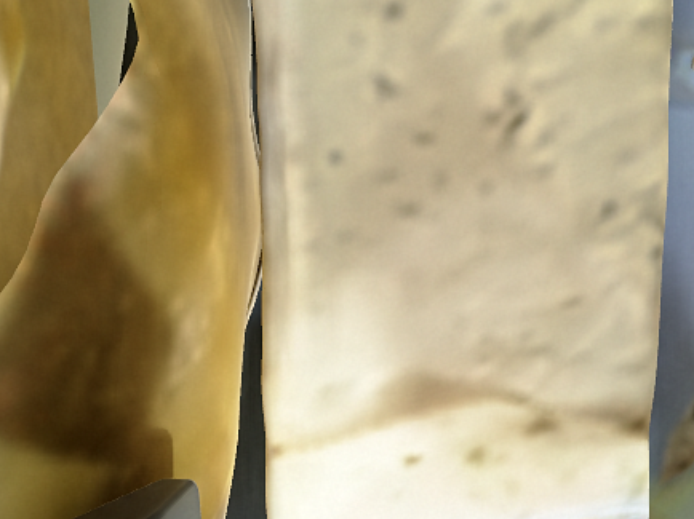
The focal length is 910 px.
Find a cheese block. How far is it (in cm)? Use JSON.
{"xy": [485, 163], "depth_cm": 11.3}
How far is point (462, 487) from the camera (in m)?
0.127
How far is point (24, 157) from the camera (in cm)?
11.2
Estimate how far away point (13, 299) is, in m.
0.092
